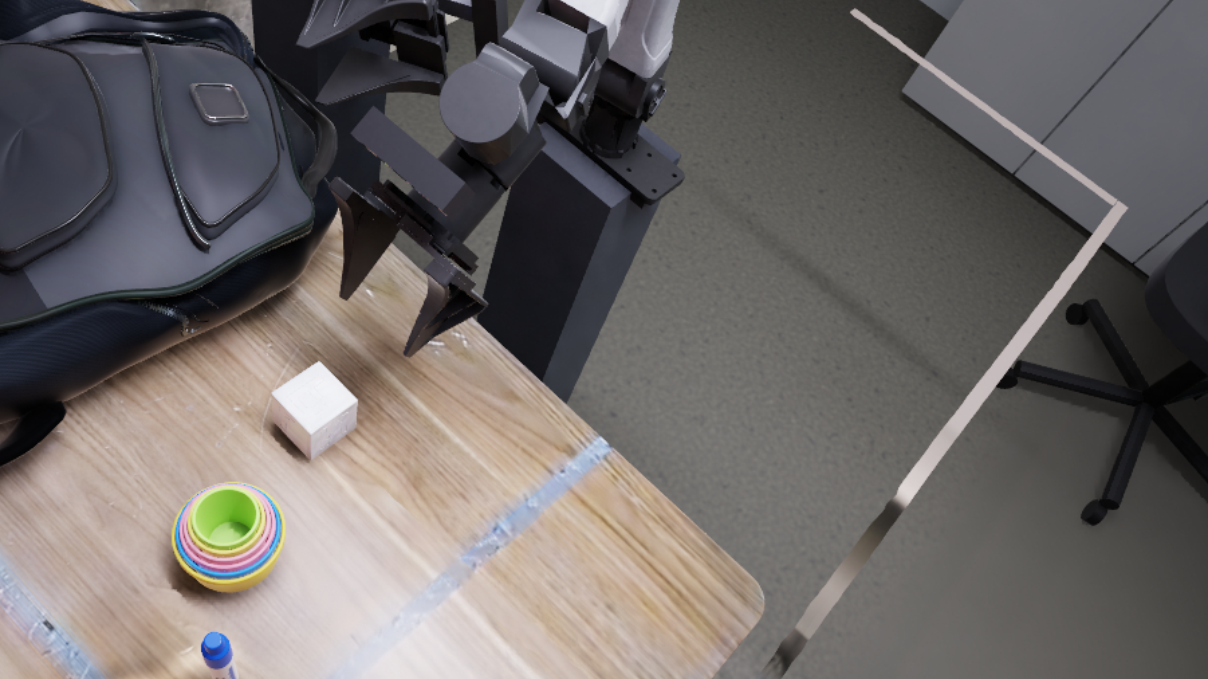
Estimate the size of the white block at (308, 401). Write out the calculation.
Physical span ≈ 7.1 cm
Edges: (292, 379), (337, 441)
Apparent span = √((337 - 292)² + (441 - 379)²) = 77 px
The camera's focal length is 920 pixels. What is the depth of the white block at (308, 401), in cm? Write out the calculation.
Depth = focal length × physical span / apparent span = 920 × 7.1 / 77 = 84.8 cm
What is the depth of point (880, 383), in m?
2.17
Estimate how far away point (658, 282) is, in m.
2.17
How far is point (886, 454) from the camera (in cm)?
207.2
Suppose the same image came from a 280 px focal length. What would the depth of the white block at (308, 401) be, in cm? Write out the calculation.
Depth = focal length × physical span / apparent span = 280 × 7.1 / 77 = 25.8 cm
